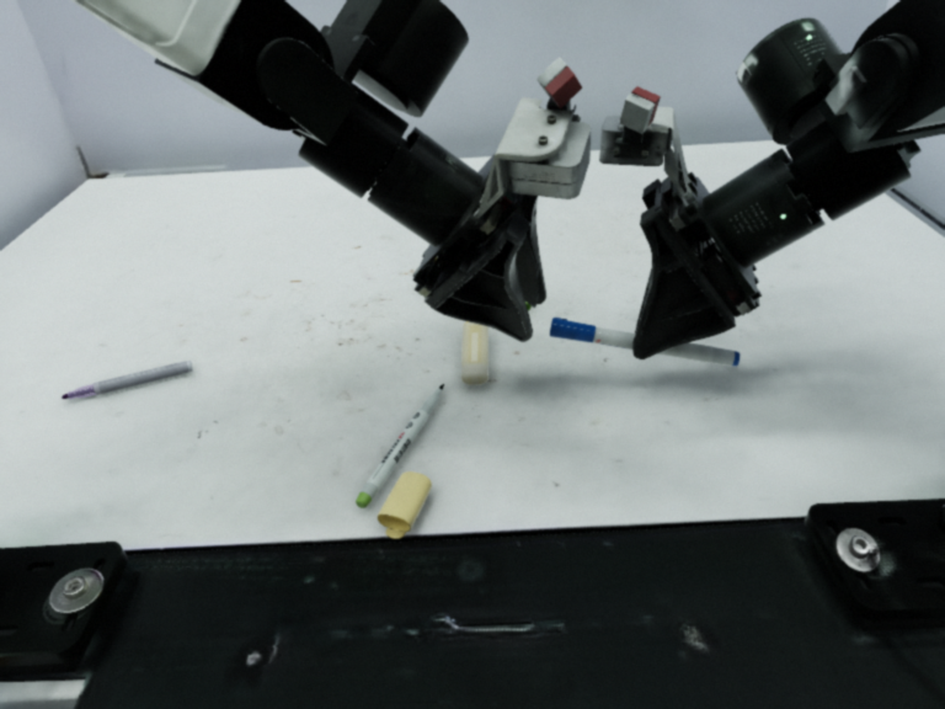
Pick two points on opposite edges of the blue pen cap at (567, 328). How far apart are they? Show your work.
Actual span ~ 3.4 cm
Endpoints: (551, 326), (594, 333)
Span in the image = sqrt((594 - 551)**2 + (333 - 326)**2) = 44 px
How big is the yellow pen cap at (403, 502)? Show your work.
Actual span ~ 4.6 cm
Endpoints: (387, 535), (418, 472)
Span in the image = sqrt((418 - 387)**2 + (535 - 472)**2) = 70 px
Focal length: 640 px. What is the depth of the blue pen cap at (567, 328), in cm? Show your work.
Distance = focal length * actual span / span in the image = 640 * 3.4 / 44 = 49.5 cm
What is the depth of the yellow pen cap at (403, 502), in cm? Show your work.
Distance = focal length * actual span / span in the image = 640 * 4.6 / 70 = 42.1 cm
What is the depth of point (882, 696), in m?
0.323
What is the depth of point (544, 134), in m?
0.351
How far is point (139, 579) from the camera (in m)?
0.403
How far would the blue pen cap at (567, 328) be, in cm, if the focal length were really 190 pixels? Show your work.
Distance = focal length * actual span / span in the image = 190 * 3.4 / 44 = 14.7 cm
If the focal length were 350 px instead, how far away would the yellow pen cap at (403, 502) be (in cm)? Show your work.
Distance = focal length * actual span / span in the image = 350 * 4.6 / 70 = 23.0 cm
